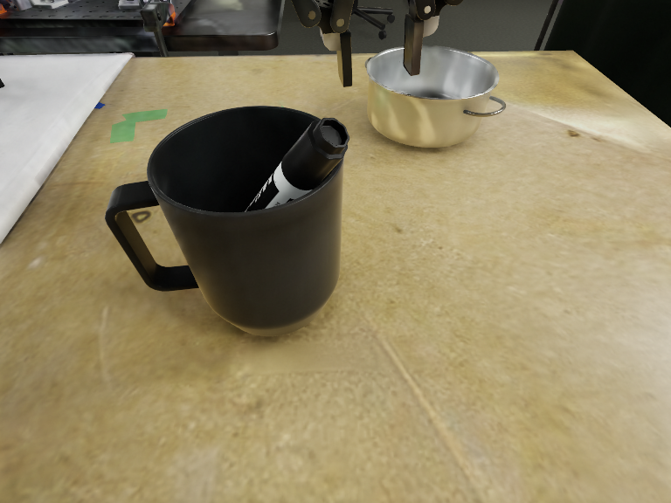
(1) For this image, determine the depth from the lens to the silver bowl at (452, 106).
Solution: 12.1 in.
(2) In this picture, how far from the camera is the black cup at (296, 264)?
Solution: 6.2 in.
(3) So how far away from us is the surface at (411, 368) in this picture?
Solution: 7.9 in.
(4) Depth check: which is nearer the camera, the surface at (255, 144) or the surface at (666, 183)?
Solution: The surface at (255, 144).
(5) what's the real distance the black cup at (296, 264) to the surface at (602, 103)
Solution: 17.1 in.
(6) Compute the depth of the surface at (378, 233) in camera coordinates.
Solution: 10.6 in.
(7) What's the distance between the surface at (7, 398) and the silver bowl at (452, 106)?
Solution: 14.0 in.
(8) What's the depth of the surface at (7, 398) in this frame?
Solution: 7.4 in.
